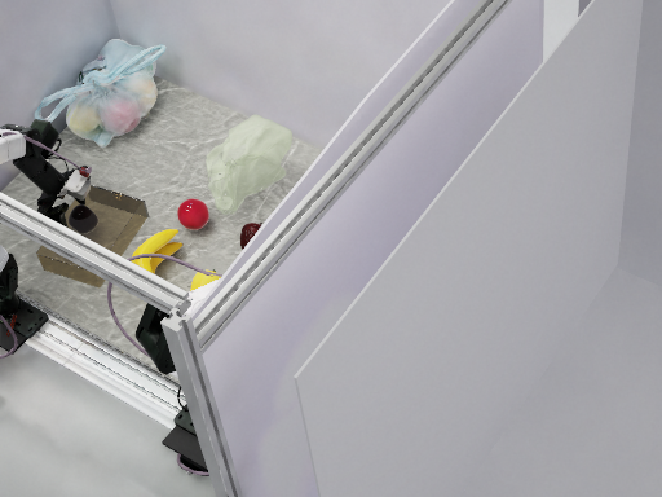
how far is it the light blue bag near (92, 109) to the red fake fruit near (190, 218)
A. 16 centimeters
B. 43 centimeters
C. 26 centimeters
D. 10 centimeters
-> B
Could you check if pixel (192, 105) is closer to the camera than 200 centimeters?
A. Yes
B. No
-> B
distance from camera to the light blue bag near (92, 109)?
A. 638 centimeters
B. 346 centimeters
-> B
